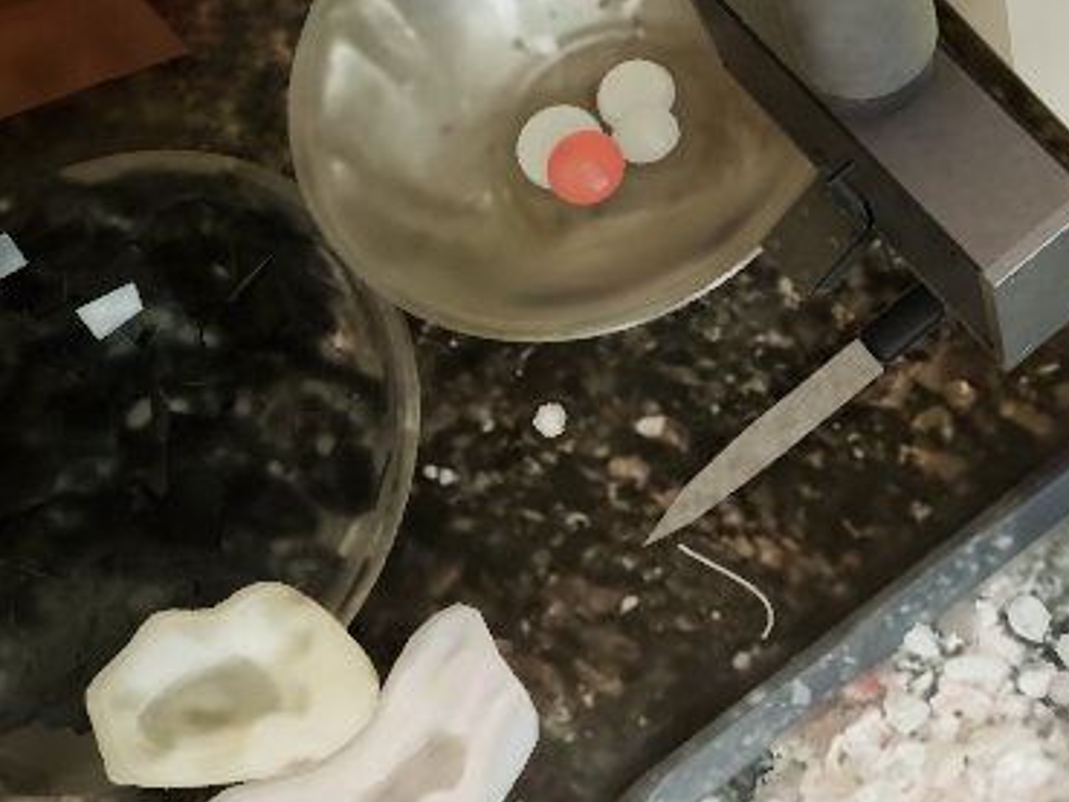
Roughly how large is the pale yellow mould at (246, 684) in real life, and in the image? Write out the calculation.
Actual size ≈ 10.3 cm
Edges: (95, 731), (362, 650)
Apparent size = √((362 − 95)² + (731 − 650)²) = 279 px
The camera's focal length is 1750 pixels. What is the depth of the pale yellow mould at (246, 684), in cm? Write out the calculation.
Distance = focal length × actual size / apparent size = 1750 × 10.3 / 279 = 64.6 cm
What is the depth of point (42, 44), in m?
0.847
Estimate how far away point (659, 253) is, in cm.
73.3
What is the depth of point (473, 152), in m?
0.782
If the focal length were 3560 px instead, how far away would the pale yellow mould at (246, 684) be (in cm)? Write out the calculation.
Distance = focal length × actual size / apparent size = 3560 × 10.3 / 279 = 131.4 cm
